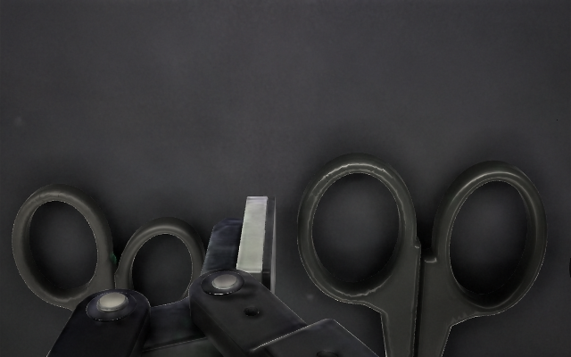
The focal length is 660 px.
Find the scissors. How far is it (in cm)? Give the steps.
Location: (411, 282)
Edges: (299, 250), (542, 264)
Size in pixels = √((542 − 299)² + (264 − 250)²) = 243 px
True size ≈ 6.1 cm
Depth = focal length × true size ÷ size in pixels = 660 × 6.1 ÷ 243 = 16.6 cm
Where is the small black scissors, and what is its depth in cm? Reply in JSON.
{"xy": [21, 253], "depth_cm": 16.9}
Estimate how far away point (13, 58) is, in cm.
15.7
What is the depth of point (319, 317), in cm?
18.3
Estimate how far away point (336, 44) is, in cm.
15.4
